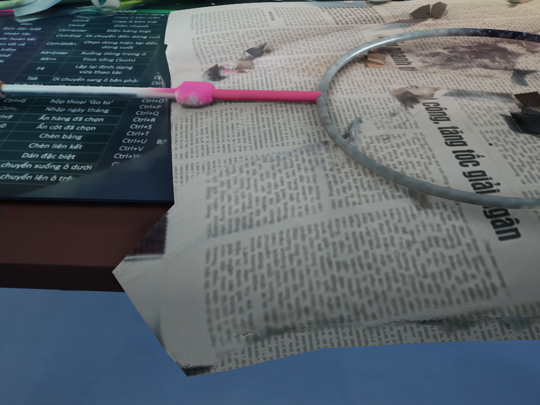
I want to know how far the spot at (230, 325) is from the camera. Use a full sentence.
The picture puts the spot at (230, 325) at a depth of 302 mm.

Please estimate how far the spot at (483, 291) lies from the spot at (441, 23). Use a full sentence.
The Euclidean distance from the spot at (483, 291) to the spot at (441, 23) measures 308 mm.

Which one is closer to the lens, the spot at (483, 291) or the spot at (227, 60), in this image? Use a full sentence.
Between the spot at (483, 291) and the spot at (227, 60), the one closer to the camera is the spot at (483, 291).

